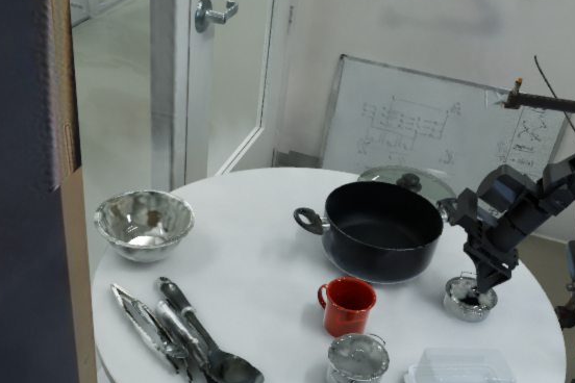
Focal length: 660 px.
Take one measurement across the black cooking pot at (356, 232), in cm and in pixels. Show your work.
Real size ≈ 28.8 cm
Edges: (293, 213), (437, 245)
Size in the image = √((437 − 293)² + (245 − 213)²) = 148 px
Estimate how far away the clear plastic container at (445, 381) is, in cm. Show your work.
Real size ≈ 15.9 cm
Edges: (414, 379), (516, 379)
Size in the image = 516 − 414 = 102 px
Depth = focal length × real size / size in the image = 660 × 15.9 / 102 = 102.9 cm
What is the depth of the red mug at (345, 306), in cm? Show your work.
Real size ≈ 9.5 cm
Edges: (324, 310), (375, 301)
Size in the image = √((375 − 324)² + (310 − 301)²) = 52 px
Depth = focal length × real size / size in the image = 660 × 9.5 / 52 = 120.6 cm
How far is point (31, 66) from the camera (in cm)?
52.4
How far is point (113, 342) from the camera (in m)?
1.159
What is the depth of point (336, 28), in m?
2.626
